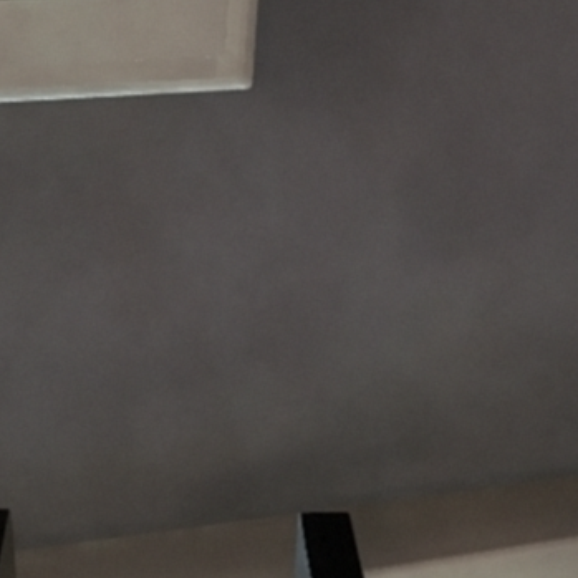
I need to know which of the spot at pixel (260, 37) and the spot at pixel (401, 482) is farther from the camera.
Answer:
the spot at pixel (401, 482)
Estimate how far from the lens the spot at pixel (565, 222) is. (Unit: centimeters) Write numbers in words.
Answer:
thirty-three centimetres
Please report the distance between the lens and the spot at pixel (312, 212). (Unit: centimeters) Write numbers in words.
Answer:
thirty centimetres
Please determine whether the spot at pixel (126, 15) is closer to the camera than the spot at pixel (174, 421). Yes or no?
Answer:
yes
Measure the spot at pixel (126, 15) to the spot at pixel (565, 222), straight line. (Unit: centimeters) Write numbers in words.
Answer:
eleven centimetres
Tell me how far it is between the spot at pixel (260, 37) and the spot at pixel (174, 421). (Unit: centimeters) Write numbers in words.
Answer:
eight centimetres
